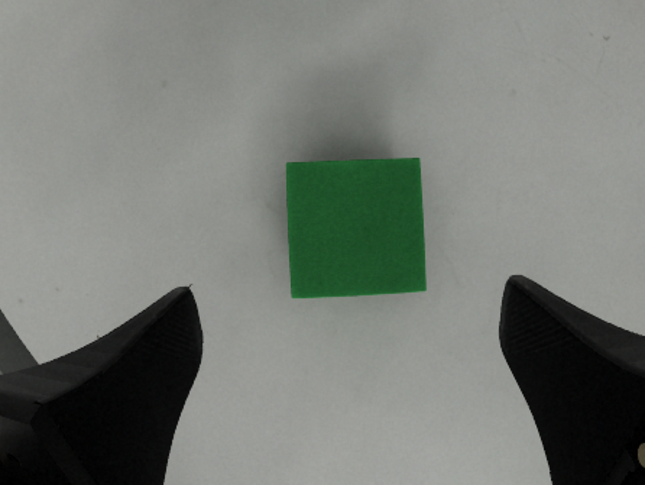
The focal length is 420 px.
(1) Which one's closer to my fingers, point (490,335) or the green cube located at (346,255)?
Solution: The green cube located at (346,255) is the closer one.
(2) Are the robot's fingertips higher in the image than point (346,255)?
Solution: No.
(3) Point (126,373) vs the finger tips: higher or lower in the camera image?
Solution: Point (126,373) is lower in the camera image.
